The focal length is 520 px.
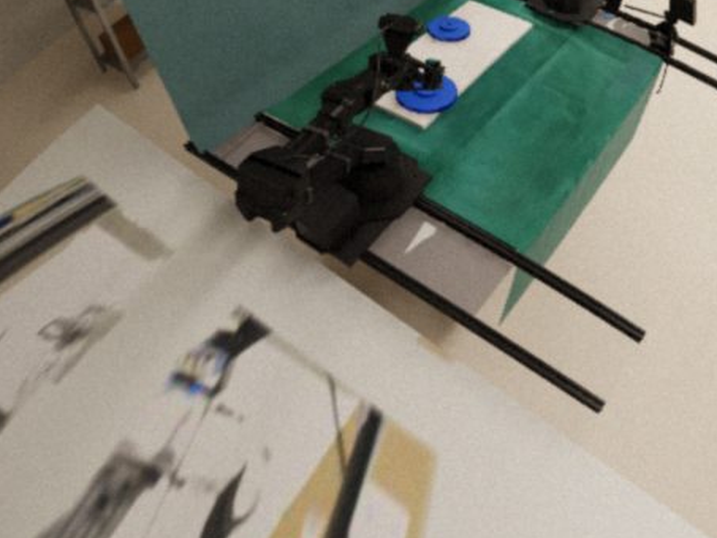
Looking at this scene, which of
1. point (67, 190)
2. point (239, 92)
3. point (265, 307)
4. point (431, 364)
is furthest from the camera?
point (67, 190)

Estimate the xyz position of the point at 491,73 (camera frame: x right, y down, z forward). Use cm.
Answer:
(33.7, -51.1, 125.7)

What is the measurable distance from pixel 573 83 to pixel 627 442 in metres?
1.10

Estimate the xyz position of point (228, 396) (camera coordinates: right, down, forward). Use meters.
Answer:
(-0.248, 0.238, 0.947)

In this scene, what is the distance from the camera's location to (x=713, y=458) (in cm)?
135.5

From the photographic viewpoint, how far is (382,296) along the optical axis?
179.3cm

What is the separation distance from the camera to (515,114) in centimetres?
117.2

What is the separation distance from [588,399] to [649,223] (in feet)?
4.42

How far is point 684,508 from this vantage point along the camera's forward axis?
1291 millimetres

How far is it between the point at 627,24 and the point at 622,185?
75.7 cm

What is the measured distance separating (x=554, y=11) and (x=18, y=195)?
168.3 centimetres

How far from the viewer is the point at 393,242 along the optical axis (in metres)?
1.03

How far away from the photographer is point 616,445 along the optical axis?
1434mm

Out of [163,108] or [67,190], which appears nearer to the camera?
[67,190]

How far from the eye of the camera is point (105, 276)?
1.12 m

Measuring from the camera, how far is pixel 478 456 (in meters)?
0.84

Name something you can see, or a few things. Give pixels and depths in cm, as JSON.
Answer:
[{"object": "white board", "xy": [481, 46], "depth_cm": 129.6}, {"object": "green tablecloth", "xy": [557, 83], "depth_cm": 122.4}]

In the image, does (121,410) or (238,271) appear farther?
(238,271)
